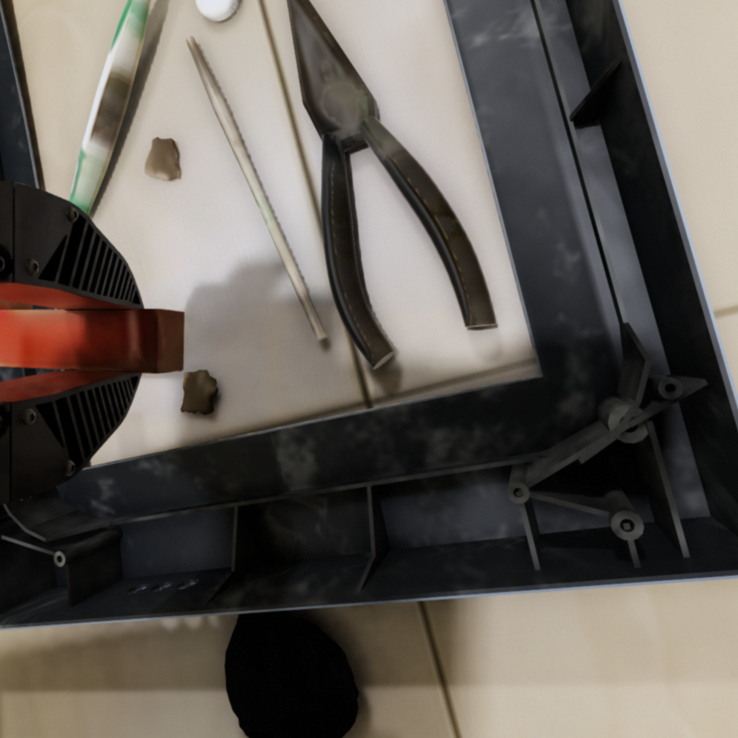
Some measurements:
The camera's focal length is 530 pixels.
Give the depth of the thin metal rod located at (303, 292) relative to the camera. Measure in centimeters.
21.1 cm.
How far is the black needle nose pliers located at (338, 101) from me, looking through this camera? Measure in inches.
Looks like 7.8 in.
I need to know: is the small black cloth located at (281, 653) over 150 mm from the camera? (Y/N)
Y.
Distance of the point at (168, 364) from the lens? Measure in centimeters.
Estimated at 16.4 cm.
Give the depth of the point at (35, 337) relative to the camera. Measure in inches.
Approximately 6.8 in.
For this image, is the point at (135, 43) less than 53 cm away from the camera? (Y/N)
Y.
